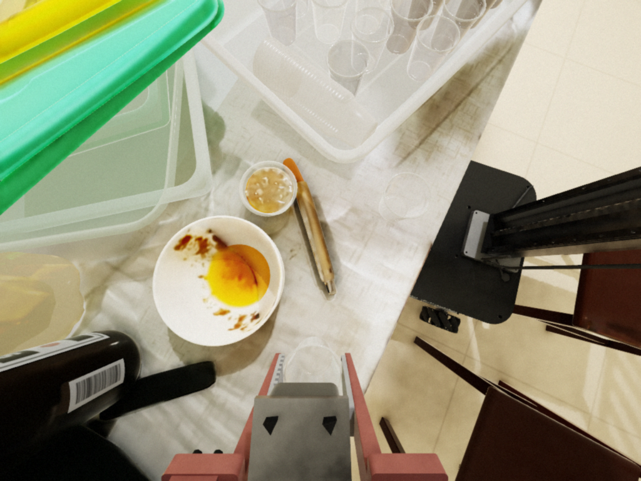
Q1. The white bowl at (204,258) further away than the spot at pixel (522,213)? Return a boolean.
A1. False

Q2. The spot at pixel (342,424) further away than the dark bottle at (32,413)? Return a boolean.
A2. False

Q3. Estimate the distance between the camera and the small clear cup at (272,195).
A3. 20 centimeters.

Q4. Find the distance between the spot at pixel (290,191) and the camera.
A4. 20 centimeters.

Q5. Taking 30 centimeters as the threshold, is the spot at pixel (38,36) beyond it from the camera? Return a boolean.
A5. False

